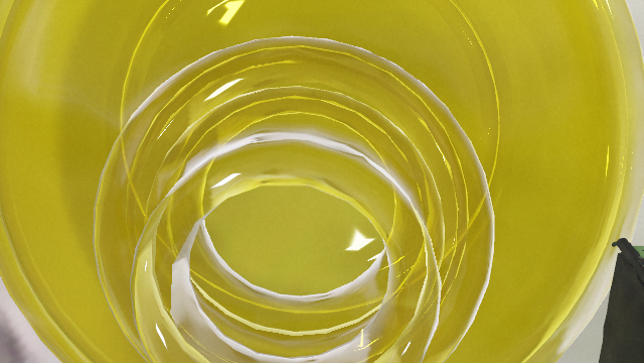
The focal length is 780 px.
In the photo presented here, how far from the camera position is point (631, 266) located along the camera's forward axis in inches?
3.84

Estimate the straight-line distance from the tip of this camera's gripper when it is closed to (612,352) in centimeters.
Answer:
4.6

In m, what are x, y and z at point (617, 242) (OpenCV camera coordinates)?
(0.039, 0.008, 0.103)

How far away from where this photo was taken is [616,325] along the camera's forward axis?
0.102 meters

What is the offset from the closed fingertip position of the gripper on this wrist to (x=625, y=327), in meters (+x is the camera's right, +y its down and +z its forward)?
(0.042, 0.006, -0.020)

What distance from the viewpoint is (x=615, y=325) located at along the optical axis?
10.3 centimetres

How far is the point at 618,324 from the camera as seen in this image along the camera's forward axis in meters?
0.102

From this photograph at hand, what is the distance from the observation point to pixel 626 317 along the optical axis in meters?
0.099

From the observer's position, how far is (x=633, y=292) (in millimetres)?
96

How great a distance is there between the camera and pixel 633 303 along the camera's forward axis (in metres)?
0.096

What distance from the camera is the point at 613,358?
0.104m

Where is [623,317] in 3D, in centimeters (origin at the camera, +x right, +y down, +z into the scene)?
(3.9, 1.7, 10.0)

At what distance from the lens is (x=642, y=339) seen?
9.4cm

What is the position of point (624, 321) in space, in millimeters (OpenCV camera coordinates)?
(39, 18, 99)
